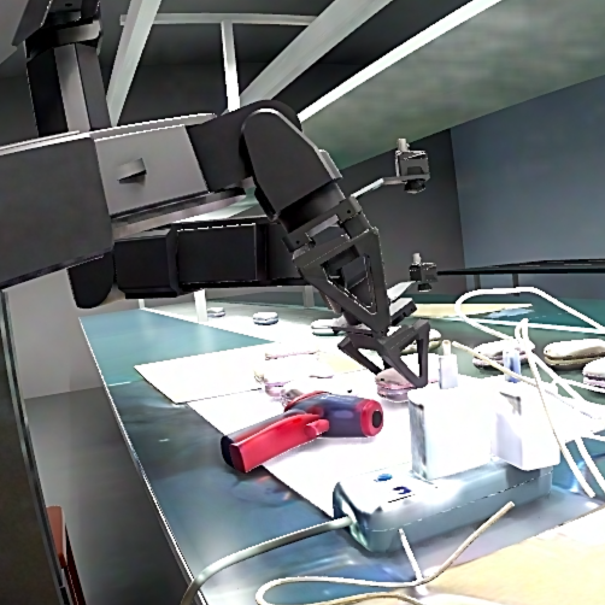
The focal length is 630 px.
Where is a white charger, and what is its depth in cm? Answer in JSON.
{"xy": [438, 445], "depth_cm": 38.8}
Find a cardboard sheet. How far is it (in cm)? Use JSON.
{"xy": [229, 366], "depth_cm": 115.4}
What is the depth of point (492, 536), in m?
0.373
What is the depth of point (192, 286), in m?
0.697
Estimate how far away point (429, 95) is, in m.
1.085
